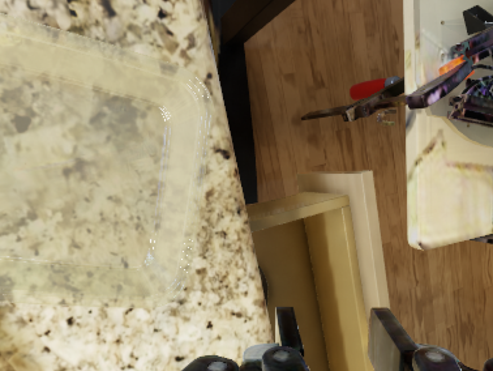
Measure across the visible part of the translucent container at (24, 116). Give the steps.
Real span ≈ 16.5 cm
Edge pixels: (41, 304), (68, 31)
Span in pixels = √((68 − 41)² + (304 − 31)²) = 274 px
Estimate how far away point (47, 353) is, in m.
0.33
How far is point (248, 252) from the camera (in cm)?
38.4
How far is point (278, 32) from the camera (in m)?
1.30
